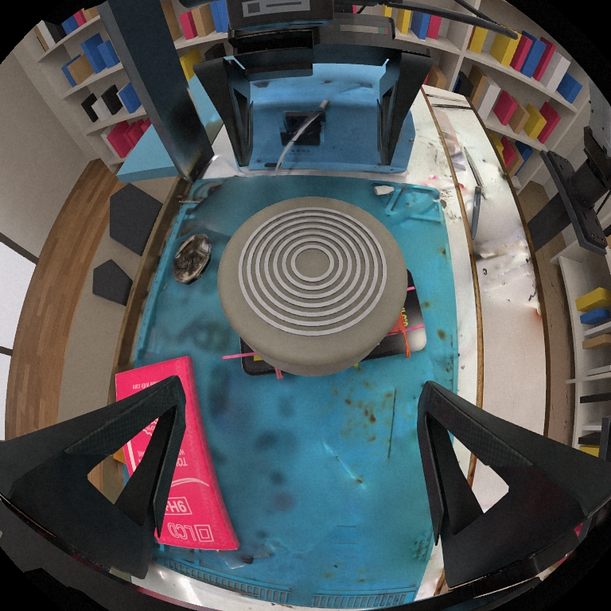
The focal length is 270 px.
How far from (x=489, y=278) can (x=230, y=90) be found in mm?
349

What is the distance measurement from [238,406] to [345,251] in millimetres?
151

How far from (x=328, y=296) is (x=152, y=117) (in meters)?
0.265

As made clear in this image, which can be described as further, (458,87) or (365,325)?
(458,87)

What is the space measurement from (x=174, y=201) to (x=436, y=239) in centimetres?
30.3

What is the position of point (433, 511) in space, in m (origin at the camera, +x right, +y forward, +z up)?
(0.045, 0.067, -0.072)

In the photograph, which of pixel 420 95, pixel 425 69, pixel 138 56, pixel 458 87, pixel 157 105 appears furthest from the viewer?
pixel 458 87

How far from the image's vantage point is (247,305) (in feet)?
0.508

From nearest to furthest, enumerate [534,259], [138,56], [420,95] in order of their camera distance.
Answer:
[138,56]
[534,259]
[420,95]

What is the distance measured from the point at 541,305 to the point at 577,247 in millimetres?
1337

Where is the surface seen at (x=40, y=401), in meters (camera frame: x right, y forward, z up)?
(-1.575, 0.956, -0.569)

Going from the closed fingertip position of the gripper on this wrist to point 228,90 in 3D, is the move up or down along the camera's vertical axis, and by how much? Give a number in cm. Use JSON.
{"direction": "up", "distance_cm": 16.6}

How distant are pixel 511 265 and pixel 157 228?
1.525ft

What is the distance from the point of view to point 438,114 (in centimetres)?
40.7

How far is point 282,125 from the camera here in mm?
225

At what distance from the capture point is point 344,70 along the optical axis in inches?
9.06

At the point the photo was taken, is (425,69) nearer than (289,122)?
Yes

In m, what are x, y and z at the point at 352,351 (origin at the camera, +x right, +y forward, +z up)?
(0.026, 0.143, -0.025)

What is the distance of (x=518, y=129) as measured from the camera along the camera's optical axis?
84.7 centimetres

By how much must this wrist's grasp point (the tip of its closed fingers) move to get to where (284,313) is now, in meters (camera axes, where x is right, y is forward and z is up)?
(-0.010, 0.056, 0.030)

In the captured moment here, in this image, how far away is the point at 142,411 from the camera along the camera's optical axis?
0.067 metres

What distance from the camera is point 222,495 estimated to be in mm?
184

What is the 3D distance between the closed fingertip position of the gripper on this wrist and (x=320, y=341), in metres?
0.053

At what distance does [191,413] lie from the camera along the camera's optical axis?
0.644 ft

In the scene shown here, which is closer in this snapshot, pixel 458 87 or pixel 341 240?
pixel 341 240

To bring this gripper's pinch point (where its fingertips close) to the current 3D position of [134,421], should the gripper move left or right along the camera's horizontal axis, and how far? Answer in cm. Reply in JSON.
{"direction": "left", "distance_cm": 4.8}

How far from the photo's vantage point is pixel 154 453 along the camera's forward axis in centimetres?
7.6
